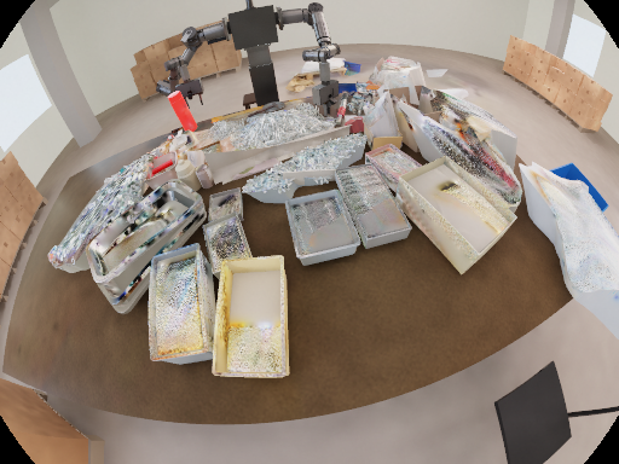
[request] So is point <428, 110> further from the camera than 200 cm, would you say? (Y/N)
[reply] N
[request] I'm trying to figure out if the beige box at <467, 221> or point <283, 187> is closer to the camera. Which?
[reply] beige box at <467, 221>
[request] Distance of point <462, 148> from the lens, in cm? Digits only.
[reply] 73.6
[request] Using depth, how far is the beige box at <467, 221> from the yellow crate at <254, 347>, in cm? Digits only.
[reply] 64.4
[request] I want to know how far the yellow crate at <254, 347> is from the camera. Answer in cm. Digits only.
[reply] 49.4
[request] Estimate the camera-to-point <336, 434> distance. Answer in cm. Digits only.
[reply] 79.0
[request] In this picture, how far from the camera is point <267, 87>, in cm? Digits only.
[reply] 144.2
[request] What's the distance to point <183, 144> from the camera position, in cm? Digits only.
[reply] 104.9
